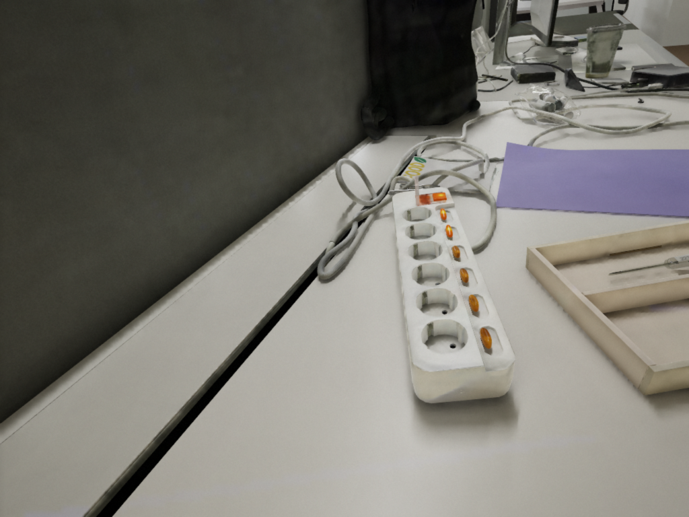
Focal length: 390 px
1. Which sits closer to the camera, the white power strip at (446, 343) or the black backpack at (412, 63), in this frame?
white power strip
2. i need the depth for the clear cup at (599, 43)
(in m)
1.168
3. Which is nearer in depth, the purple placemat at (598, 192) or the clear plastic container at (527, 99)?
purple placemat
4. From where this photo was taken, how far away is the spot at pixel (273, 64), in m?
0.628
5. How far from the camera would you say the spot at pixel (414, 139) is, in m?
0.927
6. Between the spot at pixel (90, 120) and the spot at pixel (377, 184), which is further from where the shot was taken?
spot at pixel (377, 184)
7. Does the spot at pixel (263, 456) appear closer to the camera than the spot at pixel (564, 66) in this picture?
Yes.
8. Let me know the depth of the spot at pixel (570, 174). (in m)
0.648
